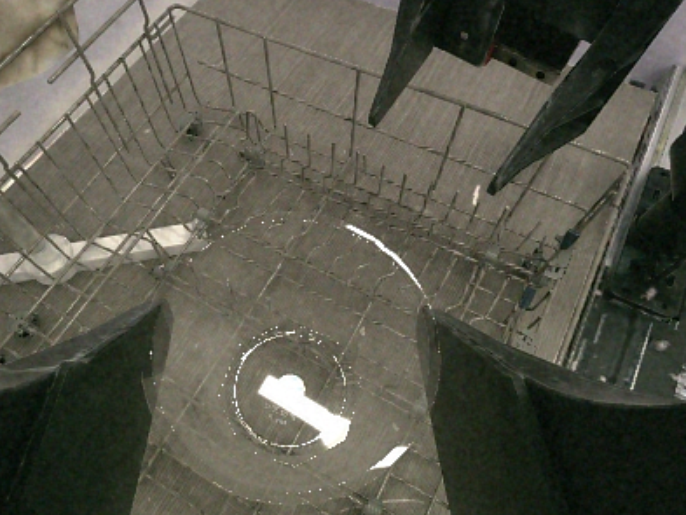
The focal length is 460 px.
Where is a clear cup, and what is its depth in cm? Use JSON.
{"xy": [278, 370], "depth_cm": 20.8}
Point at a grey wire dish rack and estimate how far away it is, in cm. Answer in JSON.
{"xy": [554, 266], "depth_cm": 44.4}
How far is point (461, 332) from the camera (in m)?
0.118
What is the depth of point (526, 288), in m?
0.475
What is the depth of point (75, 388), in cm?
8.8
